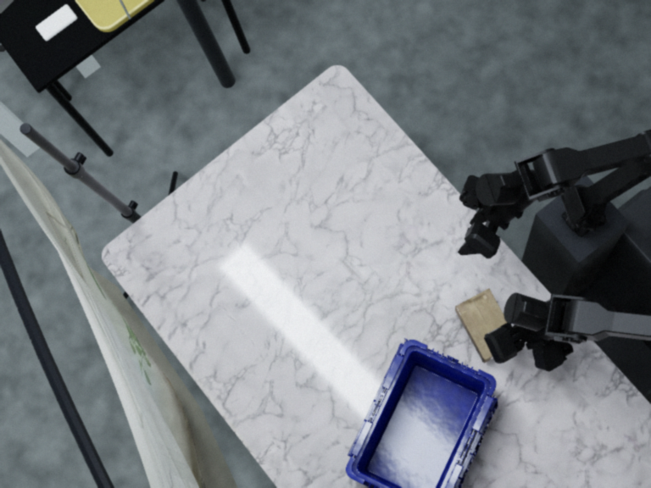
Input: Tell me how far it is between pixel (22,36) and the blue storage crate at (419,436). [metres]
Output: 1.42 meters.
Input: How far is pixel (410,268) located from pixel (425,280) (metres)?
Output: 0.04 meters.
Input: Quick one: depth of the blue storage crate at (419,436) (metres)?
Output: 2.24 meters.
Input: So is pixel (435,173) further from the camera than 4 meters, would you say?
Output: No.
